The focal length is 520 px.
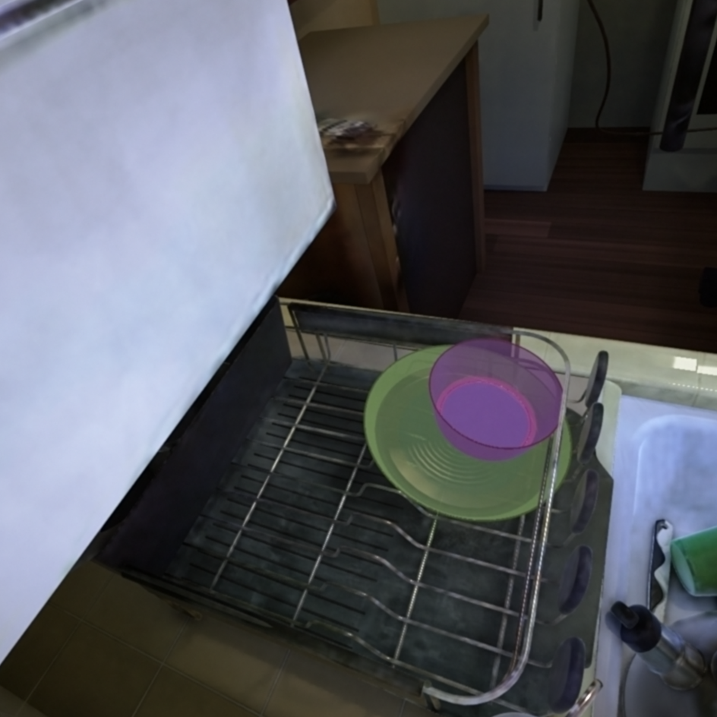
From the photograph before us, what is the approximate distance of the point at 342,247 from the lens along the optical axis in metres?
1.311

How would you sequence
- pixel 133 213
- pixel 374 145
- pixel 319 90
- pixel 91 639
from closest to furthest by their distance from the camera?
pixel 133 213 < pixel 91 639 < pixel 374 145 < pixel 319 90

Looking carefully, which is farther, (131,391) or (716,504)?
(716,504)

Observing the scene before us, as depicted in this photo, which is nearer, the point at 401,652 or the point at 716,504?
the point at 401,652

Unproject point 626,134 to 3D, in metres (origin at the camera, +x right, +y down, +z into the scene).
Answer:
(0.467, -0.391, 0.920)

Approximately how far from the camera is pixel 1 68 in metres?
0.132

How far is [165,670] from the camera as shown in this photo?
1.561 ft

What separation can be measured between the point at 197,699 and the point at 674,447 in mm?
555

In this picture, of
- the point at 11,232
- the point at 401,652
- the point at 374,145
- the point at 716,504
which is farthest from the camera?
the point at 374,145

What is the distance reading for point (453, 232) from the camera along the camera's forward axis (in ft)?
5.942

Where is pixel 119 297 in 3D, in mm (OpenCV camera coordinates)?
(-82, -21, 178)

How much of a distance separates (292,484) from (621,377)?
38.9 cm

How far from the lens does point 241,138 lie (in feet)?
0.726

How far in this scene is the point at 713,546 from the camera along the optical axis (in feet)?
1.856

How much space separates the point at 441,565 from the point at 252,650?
18.9cm

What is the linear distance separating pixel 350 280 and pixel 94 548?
3.517 feet

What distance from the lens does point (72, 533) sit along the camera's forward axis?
6.94 inches

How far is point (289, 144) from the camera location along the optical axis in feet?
0.833

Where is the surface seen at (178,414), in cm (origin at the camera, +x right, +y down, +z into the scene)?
(-7.5, 2.3, 21.4)

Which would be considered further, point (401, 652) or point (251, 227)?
point (401, 652)

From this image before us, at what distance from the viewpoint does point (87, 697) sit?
1.548ft

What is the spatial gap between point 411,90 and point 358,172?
0.392 m

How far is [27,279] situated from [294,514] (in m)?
0.442
